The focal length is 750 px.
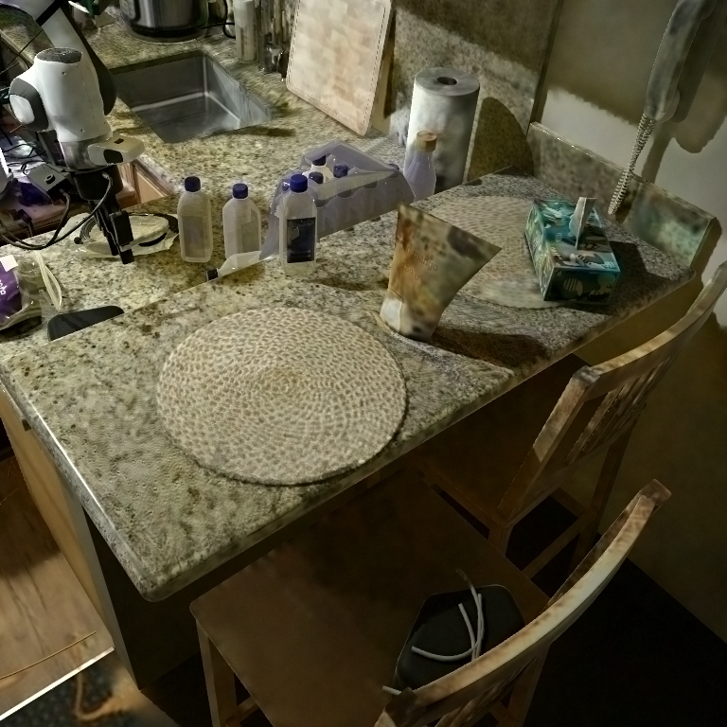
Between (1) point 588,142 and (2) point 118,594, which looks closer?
(2) point 118,594

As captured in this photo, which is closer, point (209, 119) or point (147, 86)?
point (147, 86)

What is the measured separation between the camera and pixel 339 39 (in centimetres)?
198.2

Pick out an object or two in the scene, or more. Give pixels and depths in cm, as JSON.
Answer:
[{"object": "cutting board", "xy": [327, 51], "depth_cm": 203.1}, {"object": "bag", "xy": [423, 275], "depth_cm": 118.0}, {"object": "translucent bottle", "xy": [197, 224], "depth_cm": 149.4}, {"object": "round woven placemat", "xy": [344, 386], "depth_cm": 116.1}, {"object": "tissue box", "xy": [566, 262], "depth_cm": 131.8}]

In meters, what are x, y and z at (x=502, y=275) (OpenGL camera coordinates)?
(0.260, 0.164, -1.404)

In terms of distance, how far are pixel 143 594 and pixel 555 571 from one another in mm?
1443

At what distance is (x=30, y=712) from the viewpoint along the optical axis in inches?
67.01

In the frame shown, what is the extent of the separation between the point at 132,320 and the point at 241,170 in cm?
73.3

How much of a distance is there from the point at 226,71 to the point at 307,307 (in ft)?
4.266

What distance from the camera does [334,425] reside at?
110.1 cm

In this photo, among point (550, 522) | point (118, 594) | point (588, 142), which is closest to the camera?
point (118, 594)

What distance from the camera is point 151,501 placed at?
0.988m

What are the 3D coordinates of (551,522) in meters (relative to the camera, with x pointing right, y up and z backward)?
(0.547, -0.461, -2.176)

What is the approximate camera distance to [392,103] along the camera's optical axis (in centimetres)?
197.5

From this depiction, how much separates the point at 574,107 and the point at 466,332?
24.37 inches

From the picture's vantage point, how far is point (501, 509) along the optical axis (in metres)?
1.363

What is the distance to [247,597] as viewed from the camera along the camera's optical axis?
1212 mm

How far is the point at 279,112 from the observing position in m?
2.097
